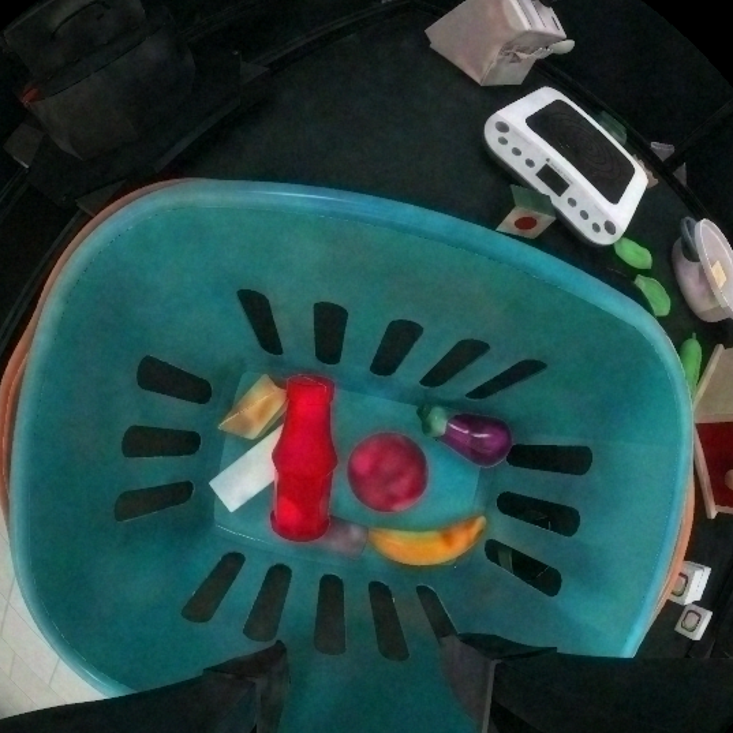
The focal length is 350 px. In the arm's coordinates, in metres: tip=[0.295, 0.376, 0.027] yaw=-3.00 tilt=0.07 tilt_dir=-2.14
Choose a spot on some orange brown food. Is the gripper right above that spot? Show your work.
Orange brown food: at (396, 542)
Where the gripper would land: (342, 528)
Gap right in the image ≈ 0.032 m
Gap up in the image ≈ -0.011 m
Image right, in the arm's axes = (cos(yaw), sin(yaw)) = (cos(-3.00), sin(-3.00)) = (-0.990, -0.141)
Image up, in the arm's axes = (-sin(yaw), cos(yaw)) = (0.141, -0.990)
Move = gap right × image right + gap up × image up = 0.032 × (-0.990, -0.141) + (-0.011) × (0.141, -0.990) = (-0.033, 0.006) m
Target = tip + move = (0.295, 0.376) + (-0.033, 0.006) = (0.262, 0.382) m
Distance to move = √((-0.033)² + 0.006²) = 0.034 m
Lined up (within 0.02 m)? 0.034 ≥ 0.02, so no
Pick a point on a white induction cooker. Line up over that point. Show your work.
White induction cooker: at (576, 180)
Where the gripper would land: (342, 528)
Gap right in the image ≈ 0.200 m
Gap up in the image ≈ 0.260 m
Image right, in the arm's axes = (cos(yaw), sin(yaw)) = (cos(-3.00), sin(-3.00)) = (-0.990, -0.141)
Image up, in the arm's axes = (-sin(yaw), cos(yaw)) = (0.141, -0.990)
Move = gap right × image right + gap up × image up = 0.200 × (-0.990, -0.141) + 0.260 × (0.141, -0.990) = (-0.161, -0.286) m
Target = tip + move = (0.295, 0.376) + (-0.161, -0.286) = (0.134, 0.090) m
Distance to move = √((-0.161)² + (-0.286)²) = 0.328 m
Lined up to begin with (within 0.02 m)? 0.328 ≥ 0.02, so no
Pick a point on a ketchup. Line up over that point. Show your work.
Ketchup: at (311, 441)
Where the gripper would land: (342, 528)
Gap right in the image ≈ -0.015 m
Gap up in the image ≈ 0.051 m
Image right, in the arm's axes = (cos(yaw), sin(yaw)) = (cos(-3.00), sin(-3.00)) = (-0.990, -0.141)
Image up, in the arm's axes = (-sin(yaw), cos(yaw)) = (0.141, -0.990)
Move = gap right × image right + gap up × image up = -0.015 × (-0.990, -0.141) + 0.051 × (0.141, -0.990) = (0.022, -0.048) m
Target = tip + move = (0.295, 0.376) + (0.022, -0.048) = (0.317, 0.328) m
Distance to move = √(0.022² + (-0.048)²) = 0.053 m
Lined up to begin with (within 0.02 m)? 0.053 ≥ 0.02, so no
